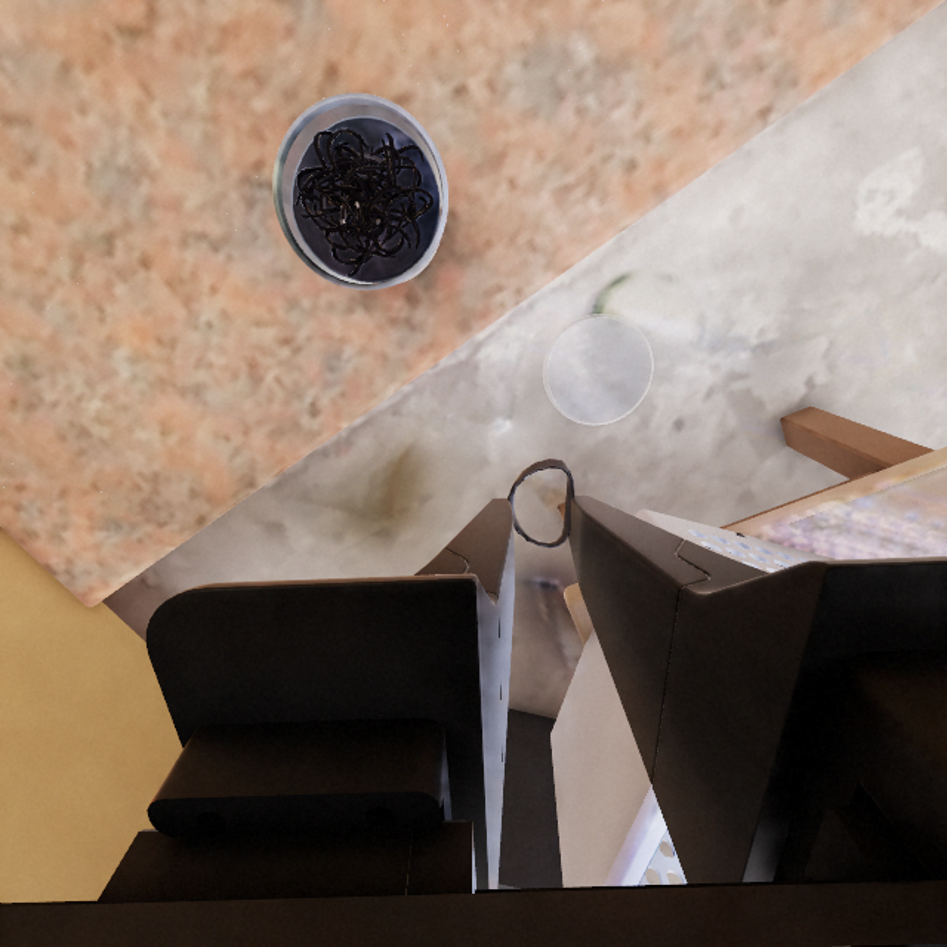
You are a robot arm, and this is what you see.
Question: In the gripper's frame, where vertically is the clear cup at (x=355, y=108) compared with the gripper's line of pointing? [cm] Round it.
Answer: 12 cm up

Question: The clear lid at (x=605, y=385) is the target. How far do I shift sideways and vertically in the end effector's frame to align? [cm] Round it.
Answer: 9 cm right, then 2 cm down

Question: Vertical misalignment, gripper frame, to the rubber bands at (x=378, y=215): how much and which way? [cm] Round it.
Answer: 8 cm up

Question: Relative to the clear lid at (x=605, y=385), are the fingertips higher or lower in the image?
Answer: lower

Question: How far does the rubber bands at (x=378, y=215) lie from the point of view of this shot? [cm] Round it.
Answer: 23 cm

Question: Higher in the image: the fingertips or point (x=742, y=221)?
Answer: point (x=742, y=221)

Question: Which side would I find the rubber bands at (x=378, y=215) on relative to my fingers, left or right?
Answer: left

